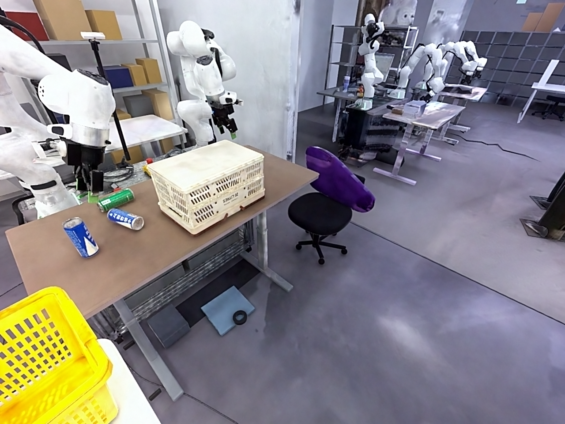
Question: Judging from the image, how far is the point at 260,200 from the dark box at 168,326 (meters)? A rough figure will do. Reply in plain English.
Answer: Around 1.0 m.

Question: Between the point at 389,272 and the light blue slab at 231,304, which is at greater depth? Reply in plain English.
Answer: That would be the point at 389,272.

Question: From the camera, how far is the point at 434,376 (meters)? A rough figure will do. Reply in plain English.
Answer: Somewhere near 1.4 m.

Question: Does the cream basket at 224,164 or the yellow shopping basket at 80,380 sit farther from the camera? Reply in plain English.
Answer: The cream basket is the more distant one.

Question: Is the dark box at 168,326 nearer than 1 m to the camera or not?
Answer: No.

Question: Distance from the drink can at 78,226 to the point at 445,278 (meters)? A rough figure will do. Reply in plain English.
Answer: roughly 2.2 m

